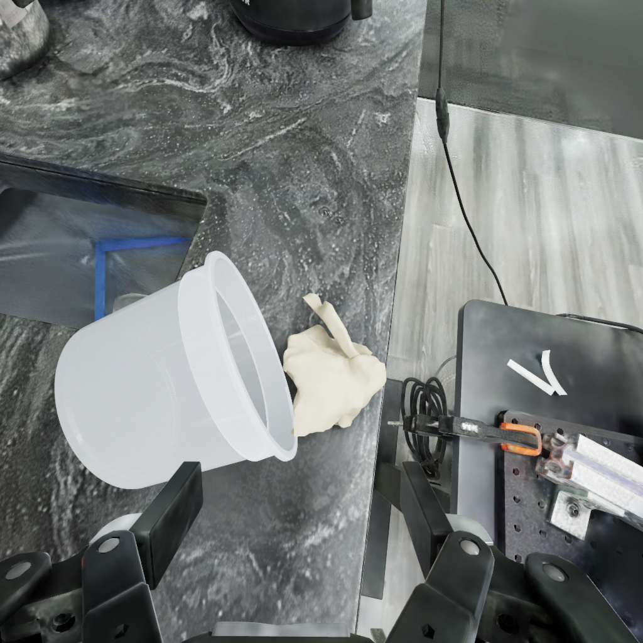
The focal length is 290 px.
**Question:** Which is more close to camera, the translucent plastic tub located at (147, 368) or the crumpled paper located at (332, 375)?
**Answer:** the translucent plastic tub

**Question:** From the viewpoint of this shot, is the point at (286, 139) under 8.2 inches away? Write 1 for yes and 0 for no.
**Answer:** 0

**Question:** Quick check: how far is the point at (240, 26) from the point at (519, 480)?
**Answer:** 24 inches

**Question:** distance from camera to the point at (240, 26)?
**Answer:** 14 inches

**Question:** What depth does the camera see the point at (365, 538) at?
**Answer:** 7 inches

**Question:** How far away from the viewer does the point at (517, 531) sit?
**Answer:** 11 inches

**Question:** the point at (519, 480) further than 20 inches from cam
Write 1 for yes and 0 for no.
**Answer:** 0

